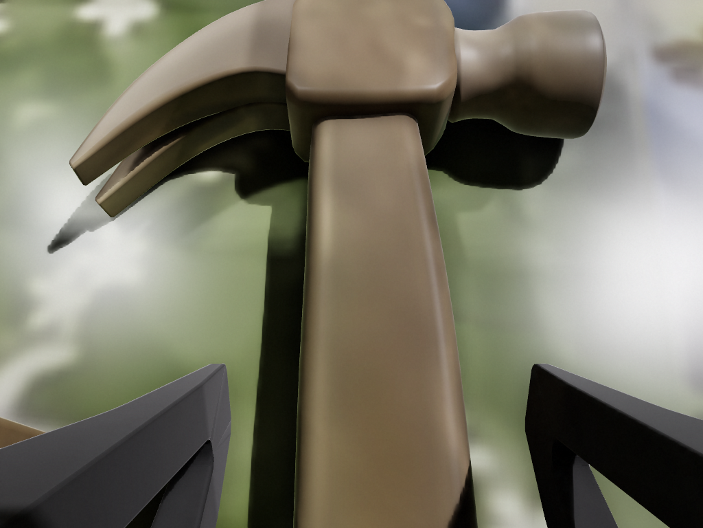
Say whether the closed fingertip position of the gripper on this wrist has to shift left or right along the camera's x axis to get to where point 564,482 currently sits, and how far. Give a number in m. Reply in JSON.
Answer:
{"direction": "right", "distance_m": 0.029}

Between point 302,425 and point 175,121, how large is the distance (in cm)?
7.7

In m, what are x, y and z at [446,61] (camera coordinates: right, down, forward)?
(0.021, -0.045, 0.139)

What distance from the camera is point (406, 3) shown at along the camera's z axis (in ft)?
0.474

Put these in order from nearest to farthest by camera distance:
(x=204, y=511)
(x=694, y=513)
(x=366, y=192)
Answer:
1. (x=694, y=513)
2. (x=204, y=511)
3. (x=366, y=192)

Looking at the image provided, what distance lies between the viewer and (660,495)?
0.068 metres

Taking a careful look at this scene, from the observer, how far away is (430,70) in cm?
13.7

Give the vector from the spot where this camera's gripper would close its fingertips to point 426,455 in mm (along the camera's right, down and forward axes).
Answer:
(8, 9, -6)

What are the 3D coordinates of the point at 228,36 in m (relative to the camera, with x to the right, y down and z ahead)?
(-0.028, -0.052, 0.143)

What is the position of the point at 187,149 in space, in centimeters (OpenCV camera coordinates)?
(-4.1, -2.8, 15.4)

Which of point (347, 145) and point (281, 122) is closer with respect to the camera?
point (347, 145)

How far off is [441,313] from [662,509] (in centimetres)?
5.6

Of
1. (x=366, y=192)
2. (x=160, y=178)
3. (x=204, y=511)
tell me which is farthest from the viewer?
(x=160, y=178)

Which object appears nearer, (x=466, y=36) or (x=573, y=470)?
(x=573, y=470)

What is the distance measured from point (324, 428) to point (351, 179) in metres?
0.051

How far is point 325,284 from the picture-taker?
0.122 m

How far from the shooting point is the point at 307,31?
5.58 inches

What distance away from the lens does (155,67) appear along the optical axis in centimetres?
14.0

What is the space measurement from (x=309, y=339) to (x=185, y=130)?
0.064m

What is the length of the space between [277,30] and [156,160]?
42 millimetres

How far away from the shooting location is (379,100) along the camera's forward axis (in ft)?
0.443

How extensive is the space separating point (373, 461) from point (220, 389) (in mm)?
29

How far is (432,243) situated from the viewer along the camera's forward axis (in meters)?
0.124

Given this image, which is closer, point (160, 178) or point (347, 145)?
point (347, 145)

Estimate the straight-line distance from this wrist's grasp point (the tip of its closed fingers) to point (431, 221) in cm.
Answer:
3.6

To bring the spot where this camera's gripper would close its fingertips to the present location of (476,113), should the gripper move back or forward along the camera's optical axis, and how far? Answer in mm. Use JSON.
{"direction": "forward", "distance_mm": 36}

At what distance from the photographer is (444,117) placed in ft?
0.484
